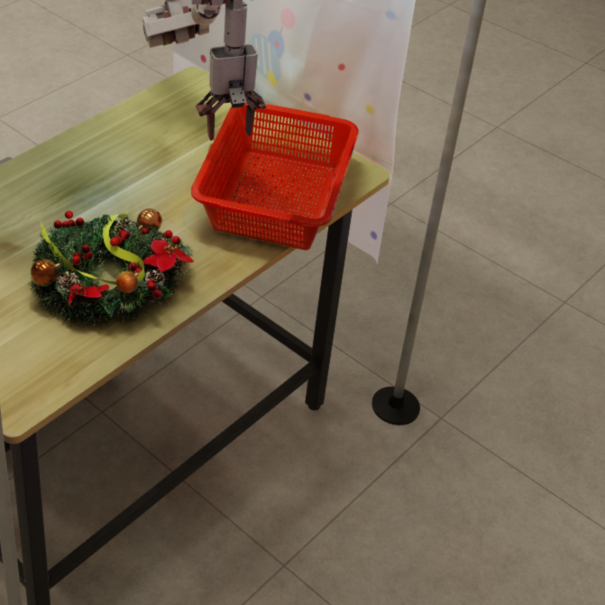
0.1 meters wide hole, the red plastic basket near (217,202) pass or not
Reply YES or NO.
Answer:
NO
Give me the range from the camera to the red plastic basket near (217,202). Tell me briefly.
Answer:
Somewhere near 2.14 meters.
